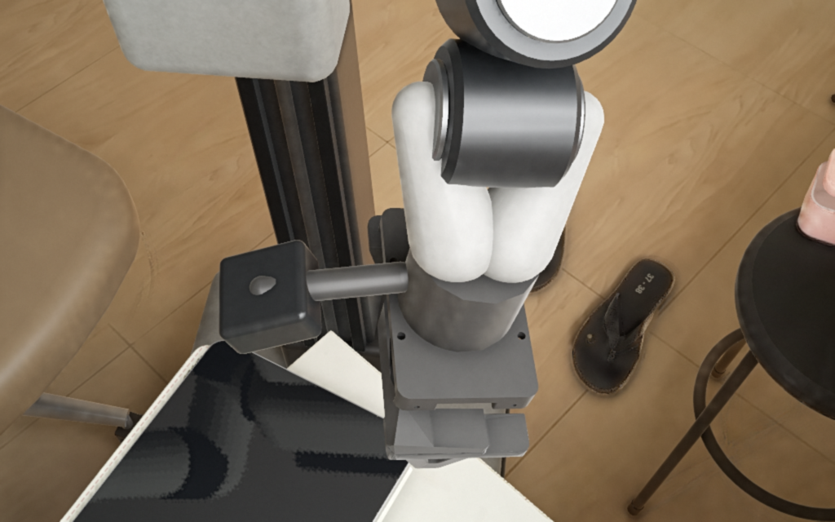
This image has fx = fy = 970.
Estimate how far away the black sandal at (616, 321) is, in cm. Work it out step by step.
Real span ≈ 9.1 cm
Edges: (594, 311), (644, 334)
Span in the image = sqrt((644 - 594)^2 + (334 - 311)^2) = 55 px
Distance = focal length * real span / span in the image = 970 * 9.1 / 55 = 160.5 cm
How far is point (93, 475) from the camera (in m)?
1.518
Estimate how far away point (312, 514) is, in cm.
64.3
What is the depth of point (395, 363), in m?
0.430
